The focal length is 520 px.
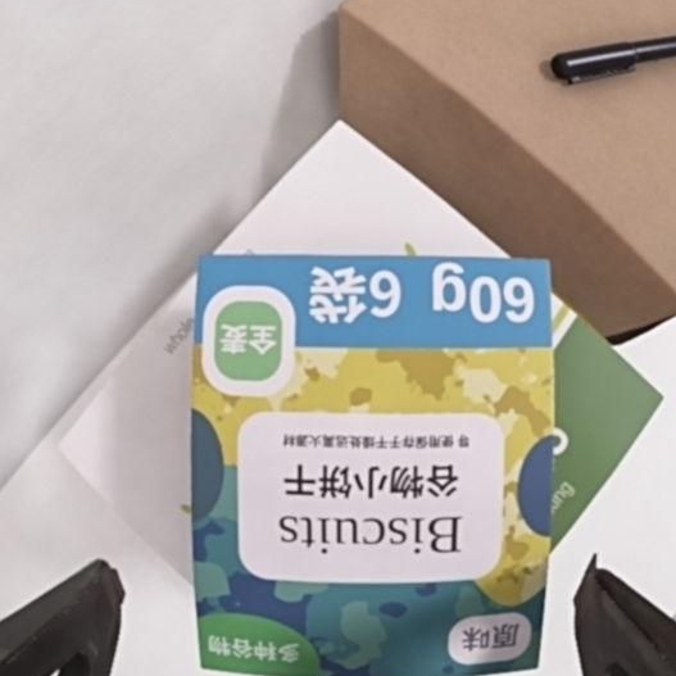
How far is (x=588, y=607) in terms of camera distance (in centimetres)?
8.4

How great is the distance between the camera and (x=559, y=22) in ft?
0.57

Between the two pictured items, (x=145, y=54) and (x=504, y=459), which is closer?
(x=504, y=459)

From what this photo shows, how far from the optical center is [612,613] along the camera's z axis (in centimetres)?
7.4

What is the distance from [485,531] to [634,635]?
0.04 m

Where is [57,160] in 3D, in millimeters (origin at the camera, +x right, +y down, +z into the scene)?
(-97, -58, 154)

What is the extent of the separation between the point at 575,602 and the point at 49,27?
19.0 centimetres

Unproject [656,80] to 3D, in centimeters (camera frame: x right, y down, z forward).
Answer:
(13.2, -10.5, 17.0)

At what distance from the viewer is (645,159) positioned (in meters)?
0.17

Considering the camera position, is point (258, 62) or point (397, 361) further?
point (258, 62)

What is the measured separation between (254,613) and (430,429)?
0.05m

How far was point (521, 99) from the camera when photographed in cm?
17.1

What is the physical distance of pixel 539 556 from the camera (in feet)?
0.32

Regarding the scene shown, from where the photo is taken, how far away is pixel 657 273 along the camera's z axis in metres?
0.16

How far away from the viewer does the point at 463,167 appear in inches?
8.45

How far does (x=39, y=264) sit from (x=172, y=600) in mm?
228

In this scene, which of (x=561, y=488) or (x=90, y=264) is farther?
(x=90, y=264)
